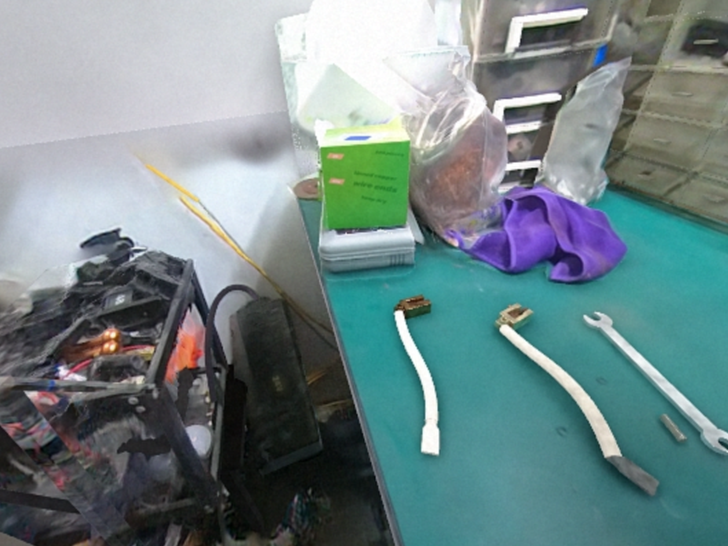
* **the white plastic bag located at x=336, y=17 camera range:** 479mm
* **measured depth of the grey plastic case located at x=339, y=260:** 398mm
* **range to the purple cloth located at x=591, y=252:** 405mm
